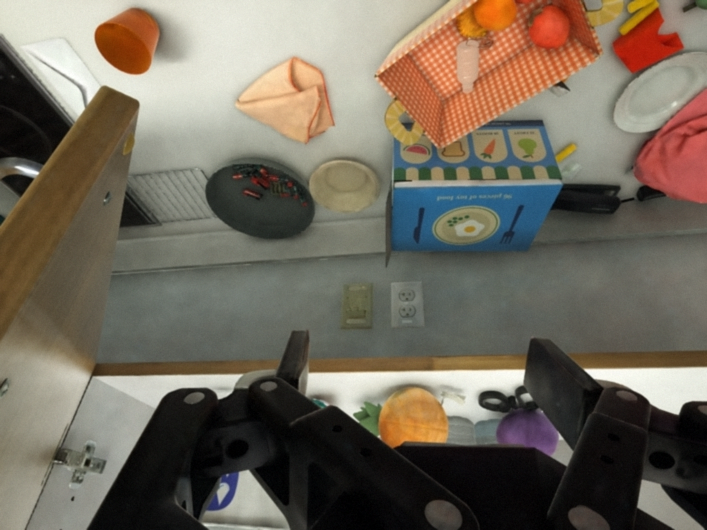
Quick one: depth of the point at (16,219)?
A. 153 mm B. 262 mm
A.
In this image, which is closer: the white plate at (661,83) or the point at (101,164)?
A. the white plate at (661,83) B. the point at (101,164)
B.
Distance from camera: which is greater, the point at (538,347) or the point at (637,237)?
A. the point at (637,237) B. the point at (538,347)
A.
